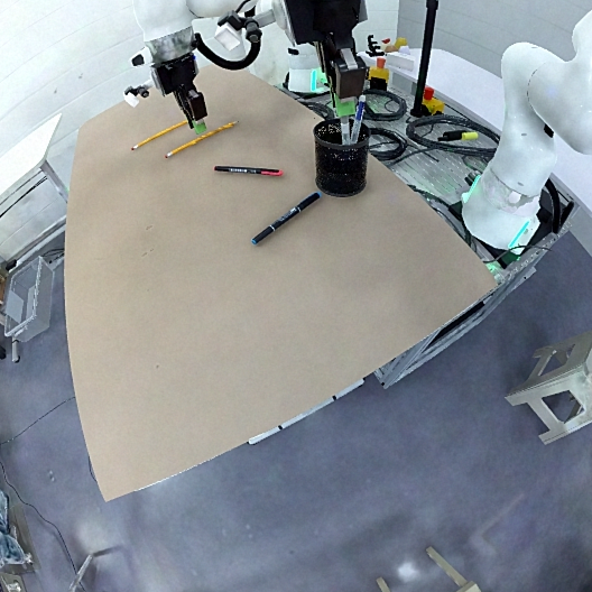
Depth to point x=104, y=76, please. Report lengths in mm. 1336 millimetres
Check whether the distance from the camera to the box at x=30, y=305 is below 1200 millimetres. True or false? False
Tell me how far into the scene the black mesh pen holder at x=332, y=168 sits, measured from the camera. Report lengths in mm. 413 millimetres
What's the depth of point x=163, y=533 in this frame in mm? 915 millimetres
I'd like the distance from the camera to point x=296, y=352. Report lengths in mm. 341 millimetres
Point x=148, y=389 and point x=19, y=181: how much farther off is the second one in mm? 402 millimetres
